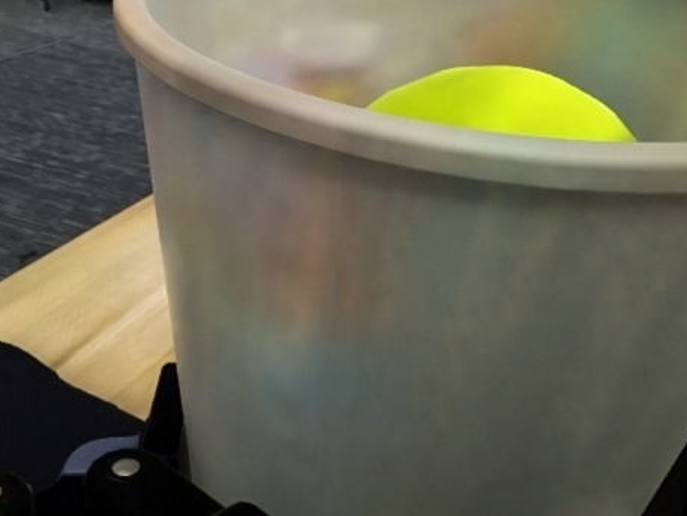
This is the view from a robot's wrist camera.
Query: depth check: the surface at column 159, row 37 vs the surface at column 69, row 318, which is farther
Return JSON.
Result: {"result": "surface at column 69, row 318"}
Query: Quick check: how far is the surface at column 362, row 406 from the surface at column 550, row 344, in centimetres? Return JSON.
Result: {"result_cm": 2.2}
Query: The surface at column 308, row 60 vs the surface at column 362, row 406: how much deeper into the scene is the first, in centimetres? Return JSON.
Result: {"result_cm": 5.8}
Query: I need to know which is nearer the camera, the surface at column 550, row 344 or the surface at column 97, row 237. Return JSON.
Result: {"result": "surface at column 550, row 344"}
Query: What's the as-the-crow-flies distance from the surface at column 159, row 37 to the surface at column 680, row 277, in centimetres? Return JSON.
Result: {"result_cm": 5.7}
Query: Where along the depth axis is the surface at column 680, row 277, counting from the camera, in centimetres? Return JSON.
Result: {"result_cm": 6.9}
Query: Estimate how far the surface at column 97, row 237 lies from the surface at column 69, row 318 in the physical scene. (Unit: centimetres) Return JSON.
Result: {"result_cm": 6.8}
